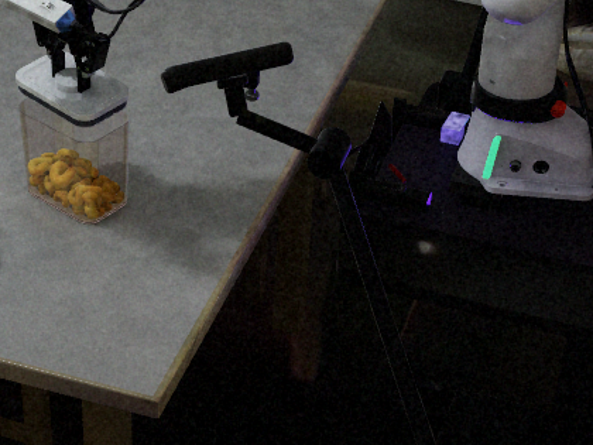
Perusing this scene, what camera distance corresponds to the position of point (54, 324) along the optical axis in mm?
2131

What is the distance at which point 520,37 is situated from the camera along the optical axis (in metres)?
2.26

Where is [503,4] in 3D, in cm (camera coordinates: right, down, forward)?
(27.6, -29.1, 214.0)

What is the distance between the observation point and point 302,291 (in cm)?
325.8

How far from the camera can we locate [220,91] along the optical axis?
8.660ft

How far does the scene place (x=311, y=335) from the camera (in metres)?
3.30

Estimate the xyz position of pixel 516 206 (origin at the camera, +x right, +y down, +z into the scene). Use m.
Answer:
(0.329, -0.023, 2.399)

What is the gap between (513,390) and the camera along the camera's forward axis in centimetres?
319.7

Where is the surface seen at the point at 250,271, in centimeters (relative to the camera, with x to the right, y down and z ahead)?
(-9.8, 10.5, 332.3)

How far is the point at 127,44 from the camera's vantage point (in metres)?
2.75

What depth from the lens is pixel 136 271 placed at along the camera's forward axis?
2.23m

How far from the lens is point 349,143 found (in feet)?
6.54
